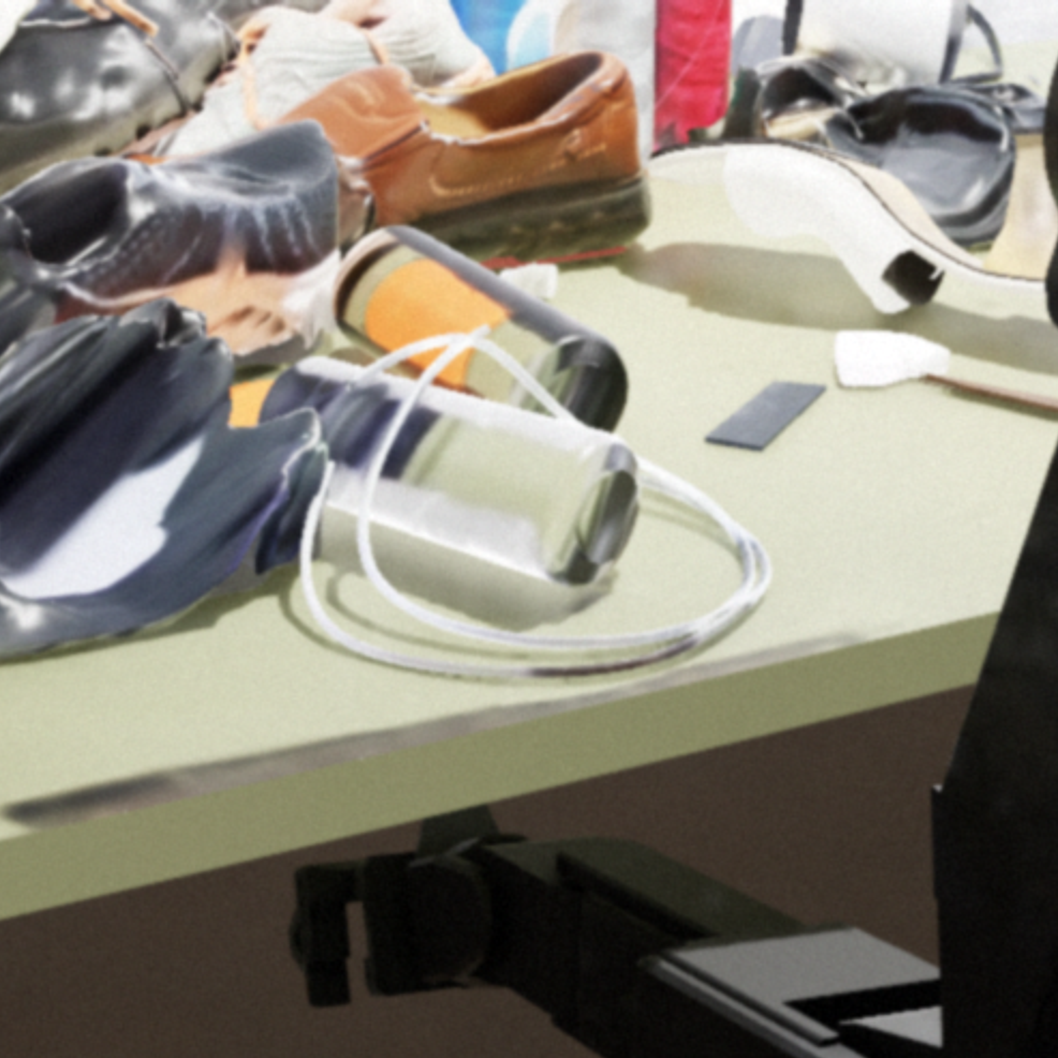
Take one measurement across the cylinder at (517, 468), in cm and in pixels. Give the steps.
True size: about 6.0 cm
Opposite edges: (486, 559), (536, 414)
Size in the image = sqrt((536 - 486)^2 + (559 - 414)^2) = 153 px
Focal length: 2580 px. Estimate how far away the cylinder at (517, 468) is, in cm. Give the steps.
Depth = focal length * true size / size in the image = 2580 * 6.0 / 153 = 101.2 cm
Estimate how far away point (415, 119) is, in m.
1.290
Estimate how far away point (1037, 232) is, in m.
1.228
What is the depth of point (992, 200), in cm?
140.5
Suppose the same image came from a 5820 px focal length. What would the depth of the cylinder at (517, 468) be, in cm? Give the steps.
Depth = focal length * true size / size in the image = 5820 * 6.0 / 153 = 228.2 cm
